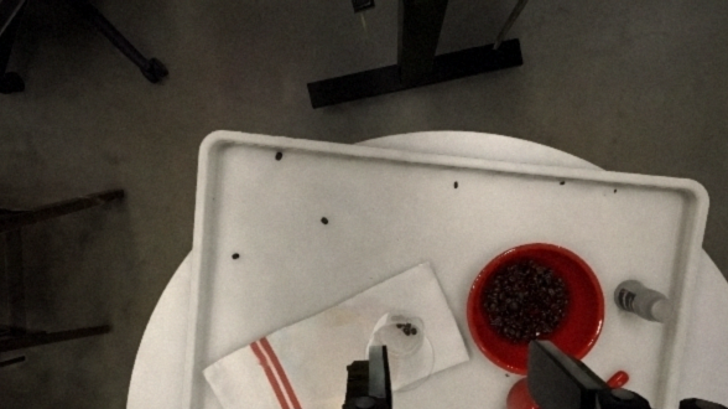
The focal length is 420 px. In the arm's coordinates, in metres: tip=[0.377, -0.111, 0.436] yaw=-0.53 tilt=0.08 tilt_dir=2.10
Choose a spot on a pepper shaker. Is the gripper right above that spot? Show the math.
Pepper shaker: pixel (650, 299)
Where the gripper would land: (414, 239)
Offset right in the image ≈ 0.276 m
Offset up in the image ≈ -0.067 m
Image right, in the arm's axes = (cos(yaw), sin(yaw)) = (cos(-0.53), sin(-0.53)) = (0.863, -0.506)
Image up, in the arm's axes = (-sin(yaw), cos(yaw)) = (0.506, 0.863)
Move = offset right × image right + offset up × image up = 0.276 × (0.863, -0.506) + (-0.067) × (0.506, 0.863) = (0.204, -0.197) m
Target = tip + move = (0.377, -0.111) + (0.204, -0.197) = (0.581, -0.308) m
Length of the move = √(0.204² + (-0.197)²) = 0.284 m
Lined up (within 0.02 m)? 0.284 ≥ 0.02, so no
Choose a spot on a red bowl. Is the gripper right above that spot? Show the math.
Red bowl: pixel (583, 332)
Where the gripper would land: (414, 239)
Offset right in the image ≈ 0.208 m
Offset up in the image ≈ -0.113 m
Image right, in the arm's axes = (cos(yaw), sin(yaw)) = (cos(-0.53), sin(-0.53)) = (0.863, -0.506)
Image up, in the arm's axes = (-sin(yaw), cos(yaw)) = (0.506, 0.863)
Move = offset right × image right + offset up × image up = 0.208 × (0.863, -0.506) + (-0.113) × (0.506, 0.863) = (0.122, -0.203) m
Target = tip + move = (0.377, -0.111) + (0.122, -0.203) = (0.499, -0.314) m
Length of the move = √(0.122² + (-0.203)²) = 0.237 m
Lined up (within 0.02 m)? 0.237 ≥ 0.02, so no
